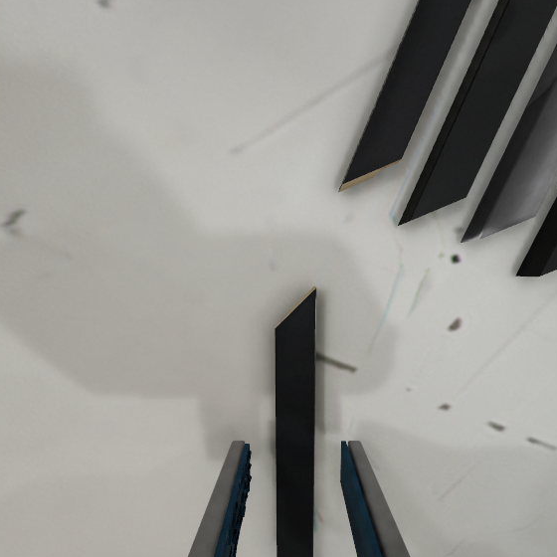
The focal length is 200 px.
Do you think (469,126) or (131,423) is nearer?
(469,126)

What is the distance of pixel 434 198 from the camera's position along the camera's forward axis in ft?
0.283

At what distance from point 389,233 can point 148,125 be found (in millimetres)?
126

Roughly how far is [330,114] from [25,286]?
0.174 meters

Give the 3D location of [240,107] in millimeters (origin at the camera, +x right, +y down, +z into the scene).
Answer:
(-16, -78, 103)

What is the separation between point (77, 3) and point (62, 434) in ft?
0.689

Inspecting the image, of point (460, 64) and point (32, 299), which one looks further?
point (32, 299)

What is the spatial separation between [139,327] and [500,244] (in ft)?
0.618

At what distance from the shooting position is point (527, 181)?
0.083 metres

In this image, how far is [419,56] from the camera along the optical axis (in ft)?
0.280

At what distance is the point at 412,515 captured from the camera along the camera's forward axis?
10.2 centimetres

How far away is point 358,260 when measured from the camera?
10.0cm

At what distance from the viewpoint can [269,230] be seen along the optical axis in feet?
0.340

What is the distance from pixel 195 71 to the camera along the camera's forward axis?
0.341 ft

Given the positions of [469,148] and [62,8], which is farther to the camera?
[62,8]

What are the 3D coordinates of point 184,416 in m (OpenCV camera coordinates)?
(-0.049, 0.076, 0.110)

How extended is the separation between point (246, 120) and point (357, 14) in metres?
0.068

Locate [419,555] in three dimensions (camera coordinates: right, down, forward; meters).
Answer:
(0.084, 0.164, 0.102)

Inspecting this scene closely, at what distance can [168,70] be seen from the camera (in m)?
0.105

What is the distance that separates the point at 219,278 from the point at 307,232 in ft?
0.165

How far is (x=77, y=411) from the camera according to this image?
0.377 ft
